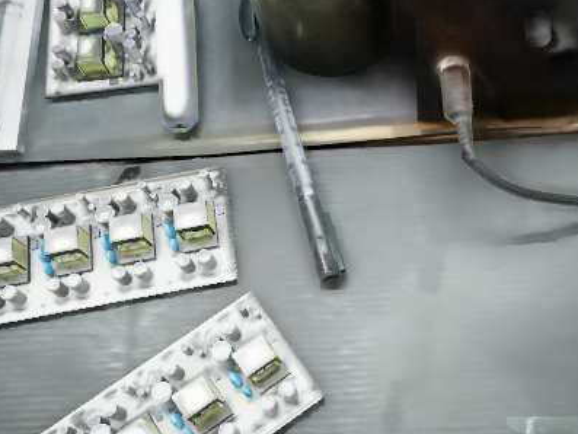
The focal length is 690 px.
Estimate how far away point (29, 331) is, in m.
0.360
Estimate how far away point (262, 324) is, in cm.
34.9
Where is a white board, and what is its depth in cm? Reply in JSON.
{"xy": [3, 147], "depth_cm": 38.5}
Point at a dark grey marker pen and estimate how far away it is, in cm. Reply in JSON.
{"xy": [299, 184], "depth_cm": 36.5}
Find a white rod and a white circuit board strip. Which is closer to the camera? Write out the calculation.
White rod: at (173, 41), depth: about 39.2 cm
White circuit board strip: at (76, 249), depth: about 35.1 cm
Depths: 35.1 < 39.2
Closer: white circuit board strip
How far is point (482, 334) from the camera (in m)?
0.347
